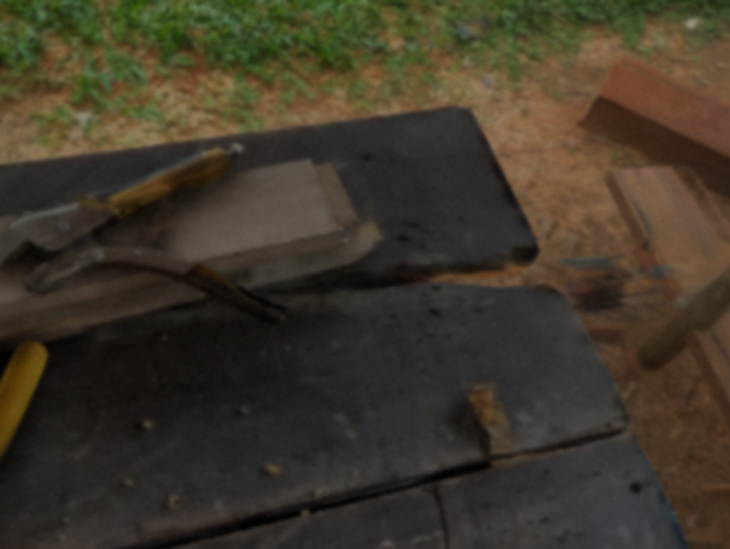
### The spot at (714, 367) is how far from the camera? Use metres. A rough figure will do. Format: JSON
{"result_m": 1.70}

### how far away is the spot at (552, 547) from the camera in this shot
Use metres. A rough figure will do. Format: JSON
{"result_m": 0.75}

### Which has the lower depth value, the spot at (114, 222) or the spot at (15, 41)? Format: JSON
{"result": "spot at (114, 222)"}

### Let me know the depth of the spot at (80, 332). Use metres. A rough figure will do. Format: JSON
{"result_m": 0.74}

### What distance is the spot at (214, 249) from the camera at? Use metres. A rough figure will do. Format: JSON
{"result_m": 0.76}

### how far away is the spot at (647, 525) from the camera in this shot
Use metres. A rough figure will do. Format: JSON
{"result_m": 0.78}

